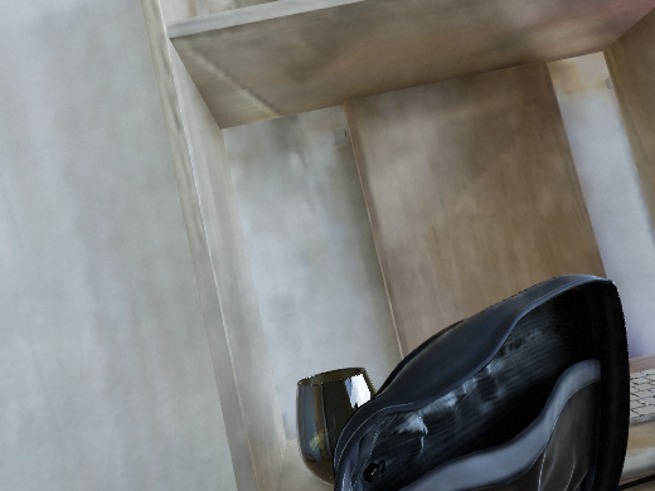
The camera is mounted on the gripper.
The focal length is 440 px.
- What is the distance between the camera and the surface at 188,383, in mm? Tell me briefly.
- The camera is 644 mm from the surface at 188,383.
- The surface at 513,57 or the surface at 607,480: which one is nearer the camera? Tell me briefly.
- The closer one is the surface at 607,480.
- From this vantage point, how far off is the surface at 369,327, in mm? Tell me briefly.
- Close to 659 mm.
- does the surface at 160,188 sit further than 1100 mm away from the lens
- No.
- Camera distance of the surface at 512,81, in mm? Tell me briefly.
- 654 mm or so.
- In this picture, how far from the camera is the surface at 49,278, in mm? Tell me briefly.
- Roughly 658 mm.
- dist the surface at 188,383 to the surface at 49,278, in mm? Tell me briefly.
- roughly 263 mm
